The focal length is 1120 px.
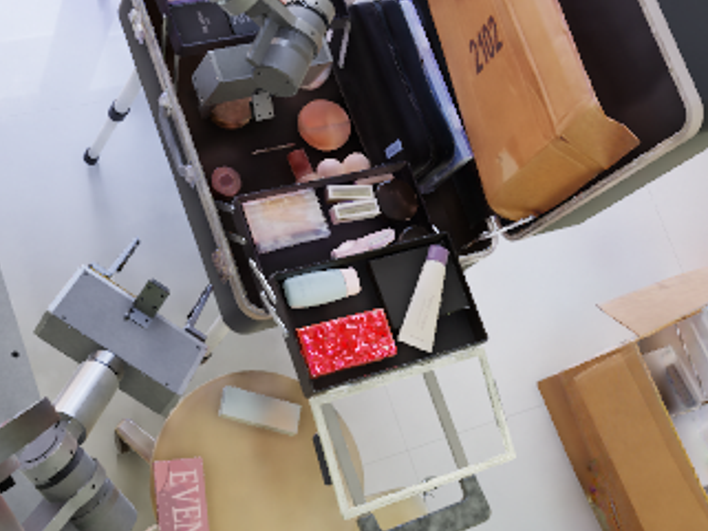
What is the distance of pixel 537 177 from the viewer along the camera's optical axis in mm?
1462

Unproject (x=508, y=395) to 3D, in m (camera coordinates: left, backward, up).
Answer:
(-0.309, -2.251, -0.261)

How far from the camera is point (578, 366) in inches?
84.37

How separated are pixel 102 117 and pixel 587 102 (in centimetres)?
107.8

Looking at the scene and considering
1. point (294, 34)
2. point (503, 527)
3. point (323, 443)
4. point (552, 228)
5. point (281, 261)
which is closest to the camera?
point (294, 34)

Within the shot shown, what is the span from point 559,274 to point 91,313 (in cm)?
141.3

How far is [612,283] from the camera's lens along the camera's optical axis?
7.998ft

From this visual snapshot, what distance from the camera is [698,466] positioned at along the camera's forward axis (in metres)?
2.136

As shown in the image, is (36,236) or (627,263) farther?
(627,263)

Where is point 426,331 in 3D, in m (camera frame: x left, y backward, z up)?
(-0.093, -1.442, -0.085)

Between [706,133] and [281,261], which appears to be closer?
[706,133]

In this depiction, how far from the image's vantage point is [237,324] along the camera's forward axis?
58.31 inches

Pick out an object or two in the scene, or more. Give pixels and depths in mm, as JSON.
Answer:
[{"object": "black zip pouch", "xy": [376, 49], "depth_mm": 1578}, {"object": "brown cardboard", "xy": [521, 58], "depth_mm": 1444}, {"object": "rectangular box", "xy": [287, 417], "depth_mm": 1616}, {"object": "pale blue cosmetic container", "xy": [327, 283], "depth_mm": 1412}, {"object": "dark round compact", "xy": [389, 199], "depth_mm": 1522}]

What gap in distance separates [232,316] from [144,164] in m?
0.734

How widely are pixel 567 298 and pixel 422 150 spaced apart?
0.927 m

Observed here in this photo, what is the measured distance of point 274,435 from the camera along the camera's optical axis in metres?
1.619

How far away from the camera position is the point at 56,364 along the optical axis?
1934mm

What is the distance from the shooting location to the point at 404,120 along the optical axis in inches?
61.30
